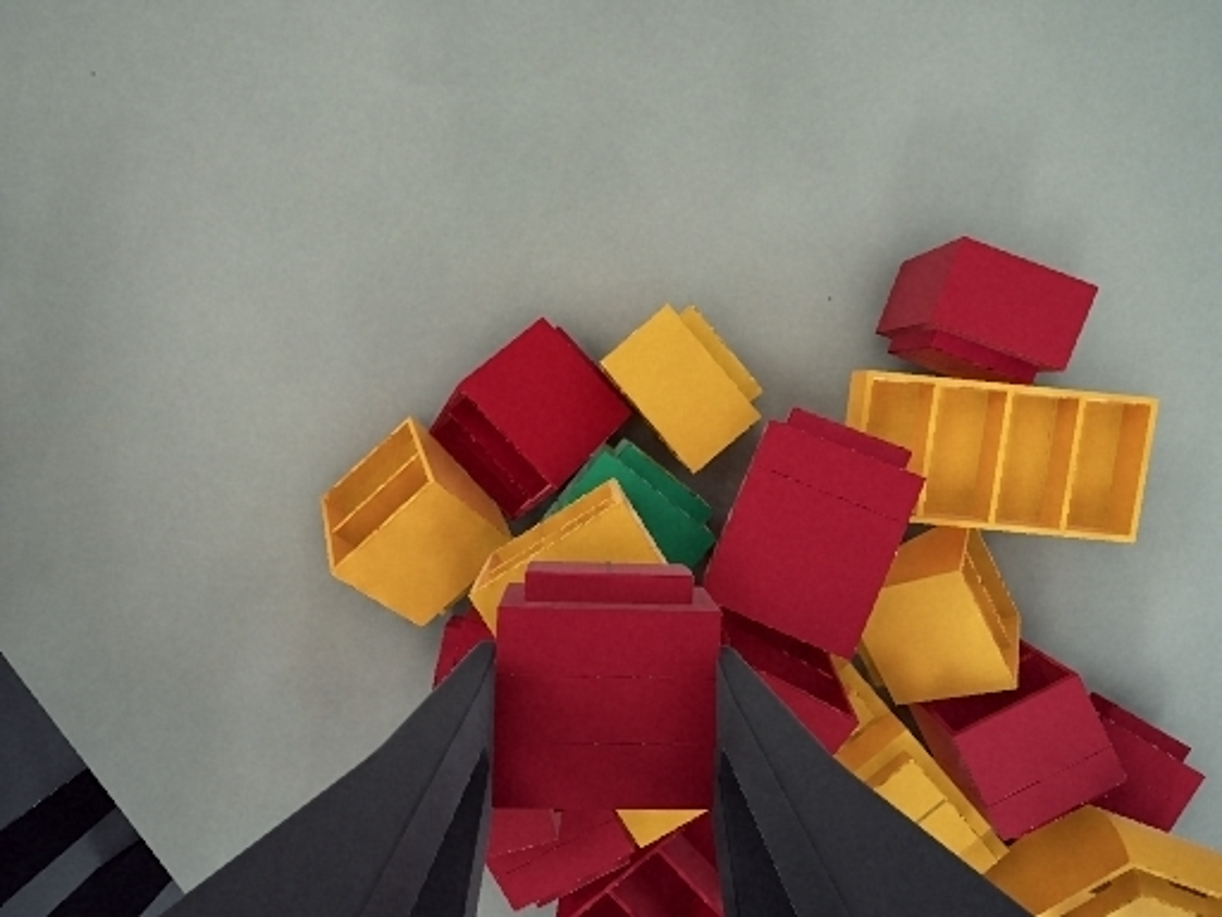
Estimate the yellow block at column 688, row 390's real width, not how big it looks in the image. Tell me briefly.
3.1 cm wide.
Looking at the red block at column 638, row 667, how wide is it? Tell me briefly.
Close to 3.1 cm.
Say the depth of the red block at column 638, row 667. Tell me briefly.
Around 10.1 cm.
